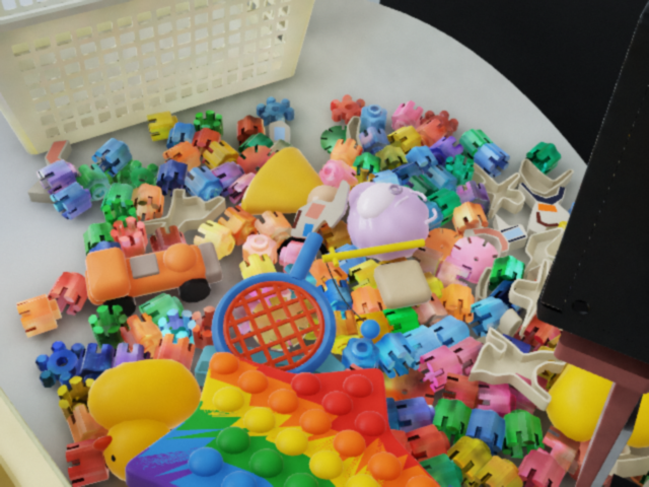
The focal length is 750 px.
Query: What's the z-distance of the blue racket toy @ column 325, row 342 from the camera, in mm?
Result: 370 millimeters
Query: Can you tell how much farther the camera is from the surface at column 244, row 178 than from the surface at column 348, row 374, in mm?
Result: 99 millimeters
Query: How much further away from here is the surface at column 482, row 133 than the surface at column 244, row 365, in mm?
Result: 142 millimeters
